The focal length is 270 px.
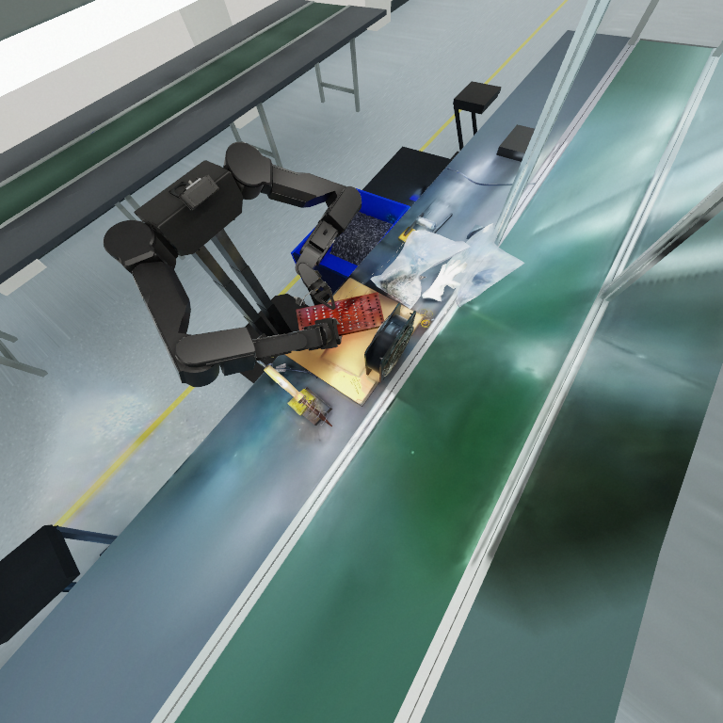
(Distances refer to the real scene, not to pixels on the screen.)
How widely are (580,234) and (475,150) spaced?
752mm

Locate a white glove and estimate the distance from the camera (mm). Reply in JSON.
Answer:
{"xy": [451, 274], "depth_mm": 1029}

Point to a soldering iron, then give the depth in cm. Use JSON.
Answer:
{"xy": [269, 368], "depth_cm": 80.6}

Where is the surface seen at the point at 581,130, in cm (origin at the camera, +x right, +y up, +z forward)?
(120.3, 126.5, 146.4)

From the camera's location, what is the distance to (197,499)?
85.1 cm

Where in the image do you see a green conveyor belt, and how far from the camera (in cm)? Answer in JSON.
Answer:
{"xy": [365, 622], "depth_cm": 69.6}

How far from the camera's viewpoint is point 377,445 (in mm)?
876

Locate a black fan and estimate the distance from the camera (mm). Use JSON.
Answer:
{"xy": [397, 335], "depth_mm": 791}

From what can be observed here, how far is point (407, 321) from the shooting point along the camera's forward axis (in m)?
0.807

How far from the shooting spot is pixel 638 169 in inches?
51.07

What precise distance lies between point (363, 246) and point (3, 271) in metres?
1.911

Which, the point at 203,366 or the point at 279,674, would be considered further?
the point at 279,674

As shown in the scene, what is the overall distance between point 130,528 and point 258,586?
17.95 inches

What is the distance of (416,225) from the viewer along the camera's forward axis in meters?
1.267

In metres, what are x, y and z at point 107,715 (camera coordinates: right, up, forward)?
(-0.628, -0.877, 0.662)

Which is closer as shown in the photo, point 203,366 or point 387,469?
point 203,366

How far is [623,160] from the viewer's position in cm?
133.4

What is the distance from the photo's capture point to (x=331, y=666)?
668 millimetres

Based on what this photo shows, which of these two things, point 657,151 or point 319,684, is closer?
point 319,684

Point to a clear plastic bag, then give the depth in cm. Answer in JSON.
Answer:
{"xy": [425, 246], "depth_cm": 107.1}

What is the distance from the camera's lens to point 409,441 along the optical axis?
87.3 cm

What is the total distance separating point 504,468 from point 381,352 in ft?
1.687
